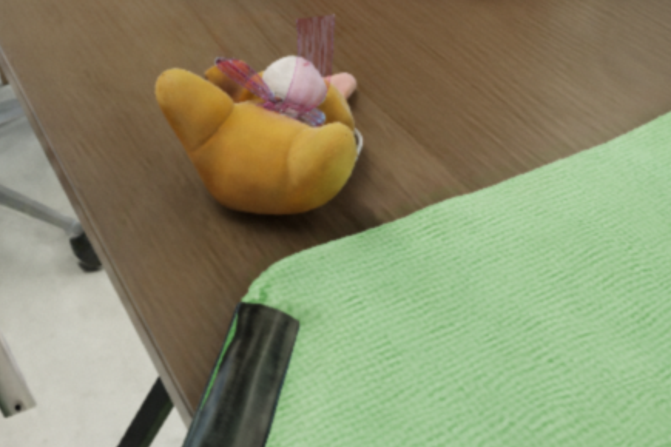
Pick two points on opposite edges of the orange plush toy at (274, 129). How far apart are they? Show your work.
Real size ≈ 4.5 cm
Edges: (249, 66), (306, 211)
Size in the image = sqrt((306 - 249)^2 + (211 - 66)^2) = 156 px
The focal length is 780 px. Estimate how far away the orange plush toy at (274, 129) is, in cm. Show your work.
Depth = focal length * real size / size in the image = 780 * 4.5 / 156 = 22.5 cm
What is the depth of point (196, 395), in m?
0.188
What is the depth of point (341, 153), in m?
0.204
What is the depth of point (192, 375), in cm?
19.2
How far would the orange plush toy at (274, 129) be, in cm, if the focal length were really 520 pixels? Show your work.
Depth = focal length * real size / size in the image = 520 * 4.5 / 156 = 15.0 cm
